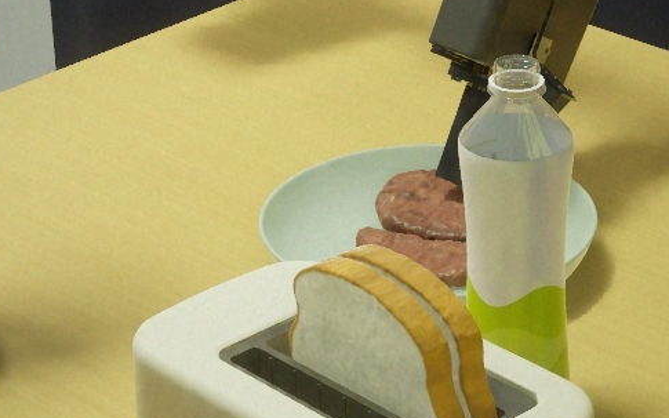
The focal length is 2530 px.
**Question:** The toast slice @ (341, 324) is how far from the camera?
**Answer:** 1.16m

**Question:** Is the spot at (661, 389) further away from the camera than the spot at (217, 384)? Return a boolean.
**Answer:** true

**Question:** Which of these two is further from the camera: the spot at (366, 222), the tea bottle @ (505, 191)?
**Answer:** the spot at (366, 222)

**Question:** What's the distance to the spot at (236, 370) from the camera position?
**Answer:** 1.18m

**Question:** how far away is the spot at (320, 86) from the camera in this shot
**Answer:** 1.89m

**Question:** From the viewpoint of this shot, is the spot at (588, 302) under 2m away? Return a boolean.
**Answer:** true

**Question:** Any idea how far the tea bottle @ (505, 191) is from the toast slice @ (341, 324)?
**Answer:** 0.24m

